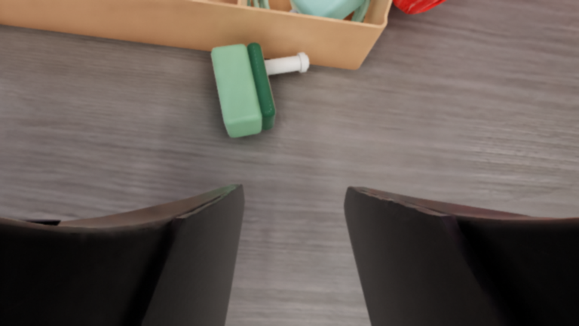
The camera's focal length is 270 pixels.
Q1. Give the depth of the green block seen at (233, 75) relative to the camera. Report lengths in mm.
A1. Depth: 150 millimetres.

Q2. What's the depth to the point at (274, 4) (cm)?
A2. I'd estimate 19.3 centimetres.

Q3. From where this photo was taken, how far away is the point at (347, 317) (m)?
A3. I'd say 0.157 metres.

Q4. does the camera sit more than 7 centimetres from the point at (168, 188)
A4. Yes

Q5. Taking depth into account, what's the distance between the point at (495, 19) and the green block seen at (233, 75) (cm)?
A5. Somewhere around 21.2 centimetres.

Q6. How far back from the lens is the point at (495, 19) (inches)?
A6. I'd say 8.5 inches.

